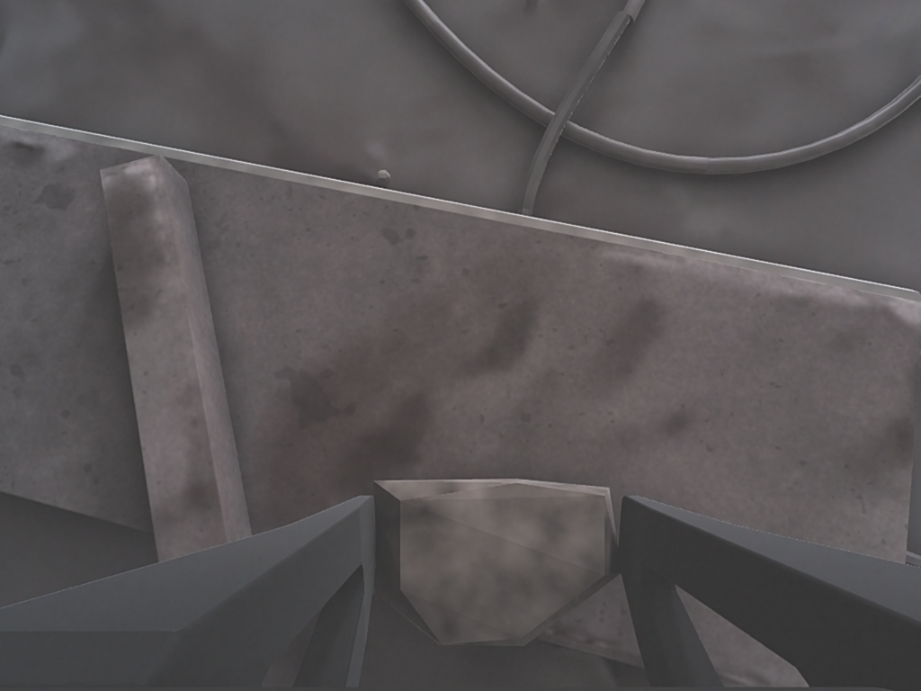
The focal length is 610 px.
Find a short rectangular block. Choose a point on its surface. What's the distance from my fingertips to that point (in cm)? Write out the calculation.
Where the fingertips would meet: at (497, 525), depth ≈ 12.0 cm
Short rectangular block: at (165, 298), depth ≈ 14.8 cm
Forward = object depth − fingertip depth = 14.8 − 12.0 = 2.8 cm
Right of the fingertips ≈ -7.8 cm
Down from the fingertips ≈ -4.7 cm
Total distance = √(forward² + right² + down²) = √(2.8² + (-7.8)² + (-4.7)²) = 9.5 cm
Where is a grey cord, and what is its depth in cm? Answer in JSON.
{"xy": [563, 118], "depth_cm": 18.8}
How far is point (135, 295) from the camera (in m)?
0.148
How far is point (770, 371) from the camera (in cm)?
15.8
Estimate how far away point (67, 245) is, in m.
0.168
